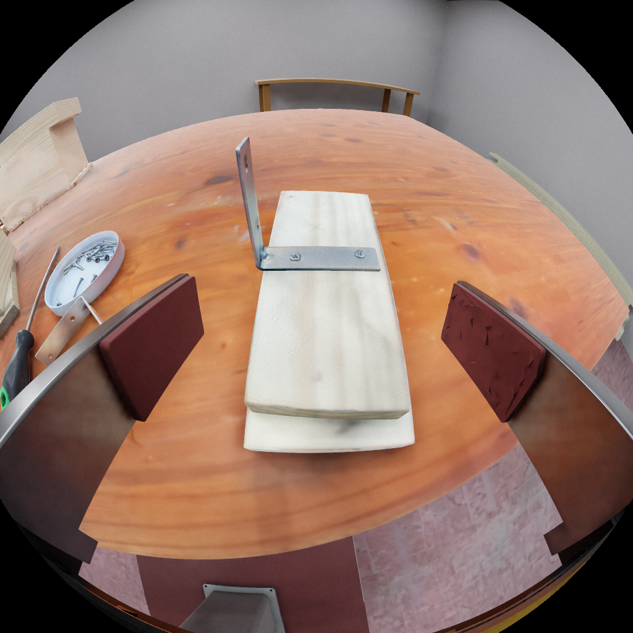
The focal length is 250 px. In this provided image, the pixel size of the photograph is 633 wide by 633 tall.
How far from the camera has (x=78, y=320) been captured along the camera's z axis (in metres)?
0.132

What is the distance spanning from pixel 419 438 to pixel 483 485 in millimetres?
1076

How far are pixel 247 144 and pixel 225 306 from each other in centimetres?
9.7

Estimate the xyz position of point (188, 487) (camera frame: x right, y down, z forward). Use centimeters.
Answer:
(-6.1, 8.1, 9.0)

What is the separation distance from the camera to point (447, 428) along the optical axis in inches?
4.34

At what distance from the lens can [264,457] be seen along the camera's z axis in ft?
0.335

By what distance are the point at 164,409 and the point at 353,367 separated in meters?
0.101

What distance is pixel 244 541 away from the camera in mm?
77

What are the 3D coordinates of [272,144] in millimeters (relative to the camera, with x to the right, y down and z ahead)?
(-70, -271, 328)

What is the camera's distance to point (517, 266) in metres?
0.188

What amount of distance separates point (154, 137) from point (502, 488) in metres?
1.746

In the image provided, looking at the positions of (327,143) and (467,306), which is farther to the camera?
(327,143)

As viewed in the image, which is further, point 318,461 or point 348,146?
point 348,146

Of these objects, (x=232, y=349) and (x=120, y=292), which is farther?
(x=120, y=292)

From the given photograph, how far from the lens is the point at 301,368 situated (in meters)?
0.095

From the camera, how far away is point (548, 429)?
3.2cm

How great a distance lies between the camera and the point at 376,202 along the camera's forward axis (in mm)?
225
